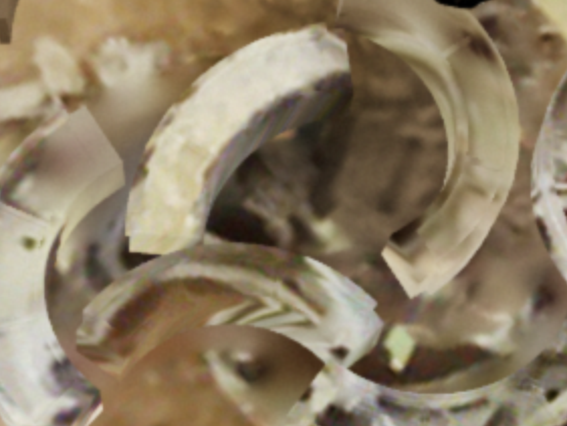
Input: Estimate depth: the surface at 65,396.
Output: 0.895 m
Input: Based on this photo, what's the distance between the surface at 65,396 and the surface at 9,364?
Output: 0.022 m
Input: Estimate the camera's range to the surface at 5,176.
Output: 0.921 m
